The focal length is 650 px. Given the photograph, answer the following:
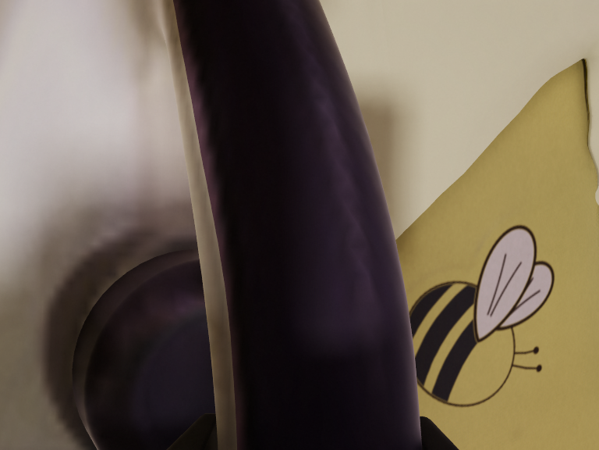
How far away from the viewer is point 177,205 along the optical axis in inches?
5.72

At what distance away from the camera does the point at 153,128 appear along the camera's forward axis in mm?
141

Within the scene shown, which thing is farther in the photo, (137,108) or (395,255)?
(137,108)

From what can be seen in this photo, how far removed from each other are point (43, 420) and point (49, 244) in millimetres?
37

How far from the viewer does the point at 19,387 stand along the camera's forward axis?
0.437 feet

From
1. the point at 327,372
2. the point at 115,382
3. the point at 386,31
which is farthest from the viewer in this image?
the point at 386,31

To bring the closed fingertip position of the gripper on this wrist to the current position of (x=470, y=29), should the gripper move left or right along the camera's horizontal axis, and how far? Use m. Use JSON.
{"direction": "right", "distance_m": 0.066}

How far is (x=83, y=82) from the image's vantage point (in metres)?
0.138

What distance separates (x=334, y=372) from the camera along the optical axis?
85 mm

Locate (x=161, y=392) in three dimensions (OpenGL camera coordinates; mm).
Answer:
(-28, -34, -129)

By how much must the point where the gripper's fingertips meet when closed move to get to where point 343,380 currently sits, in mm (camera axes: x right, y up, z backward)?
(3, 18, 28)

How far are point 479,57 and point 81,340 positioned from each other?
199mm

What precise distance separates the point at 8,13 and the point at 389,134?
0.156 meters

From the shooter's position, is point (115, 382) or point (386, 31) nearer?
point (115, 382)

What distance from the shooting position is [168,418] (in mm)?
131

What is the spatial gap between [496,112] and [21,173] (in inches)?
8.03

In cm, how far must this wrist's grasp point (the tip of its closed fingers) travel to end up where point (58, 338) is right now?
5.9

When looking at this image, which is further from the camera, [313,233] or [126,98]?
[126,98]

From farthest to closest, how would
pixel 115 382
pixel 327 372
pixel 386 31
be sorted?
pixel 386 31 > pixel 115 382 > pixel 327 372

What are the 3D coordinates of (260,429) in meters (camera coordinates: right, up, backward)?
(-0.005, -0.028, -0.087)

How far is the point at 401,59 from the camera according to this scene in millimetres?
252

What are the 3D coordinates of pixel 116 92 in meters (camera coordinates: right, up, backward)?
(-0.039, 0.028, -0.138)

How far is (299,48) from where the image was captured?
0.098 metres

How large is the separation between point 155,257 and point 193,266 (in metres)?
0.013

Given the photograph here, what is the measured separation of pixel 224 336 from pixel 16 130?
0.076 meters

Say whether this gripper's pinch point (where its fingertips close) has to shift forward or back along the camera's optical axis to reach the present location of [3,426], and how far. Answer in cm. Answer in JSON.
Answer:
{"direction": "forward", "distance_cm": 1.9}

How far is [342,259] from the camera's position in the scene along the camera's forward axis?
0.288 feet
